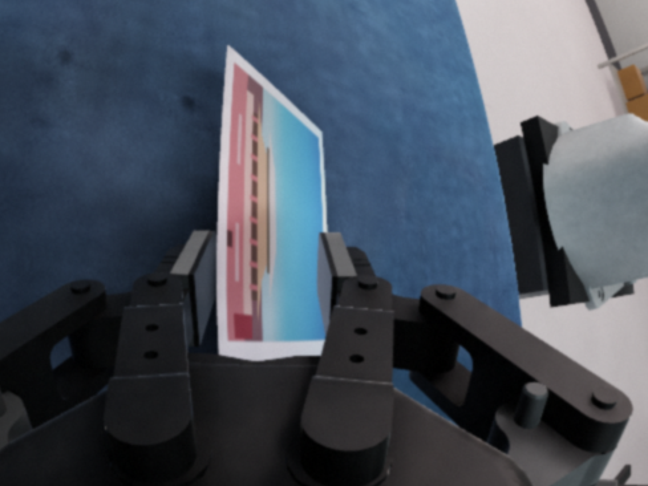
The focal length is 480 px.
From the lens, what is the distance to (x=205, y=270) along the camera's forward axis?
0.445 ft

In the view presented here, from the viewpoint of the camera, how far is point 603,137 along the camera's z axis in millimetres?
366

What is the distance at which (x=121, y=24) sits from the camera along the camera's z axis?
0.193 meters

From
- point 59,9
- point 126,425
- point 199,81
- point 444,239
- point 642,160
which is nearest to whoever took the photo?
point 126,425

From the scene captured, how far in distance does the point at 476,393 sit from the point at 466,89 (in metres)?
0.315

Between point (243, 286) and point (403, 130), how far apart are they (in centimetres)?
17.7

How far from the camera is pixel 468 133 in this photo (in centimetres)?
34.5

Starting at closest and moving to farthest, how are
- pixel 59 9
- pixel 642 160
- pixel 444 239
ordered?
1. pixel 59 9
2. pixel 444 239
3. pixel 642 160

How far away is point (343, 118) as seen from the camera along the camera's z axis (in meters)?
0.267

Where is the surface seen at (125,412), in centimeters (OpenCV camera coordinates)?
(-2.6, 2.3, 5.8)

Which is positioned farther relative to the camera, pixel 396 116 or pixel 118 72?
pixel 396 116

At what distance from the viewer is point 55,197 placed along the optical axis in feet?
0.541

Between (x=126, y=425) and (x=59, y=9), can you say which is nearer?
(x=126, y=425)

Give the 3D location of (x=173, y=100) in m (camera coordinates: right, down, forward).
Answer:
(-0.068, -0.064, 0.204)

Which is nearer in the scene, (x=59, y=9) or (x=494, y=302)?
(x=59, y=9)

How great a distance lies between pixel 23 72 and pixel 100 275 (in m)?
0.091

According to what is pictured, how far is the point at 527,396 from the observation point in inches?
3.01

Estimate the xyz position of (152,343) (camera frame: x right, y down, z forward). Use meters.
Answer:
(-0.030, 0.018, 0.079)

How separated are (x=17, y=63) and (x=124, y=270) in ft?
0.324

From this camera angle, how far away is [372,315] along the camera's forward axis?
0.303 feet

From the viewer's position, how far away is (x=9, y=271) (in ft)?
0.492

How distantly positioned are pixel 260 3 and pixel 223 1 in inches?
0.98
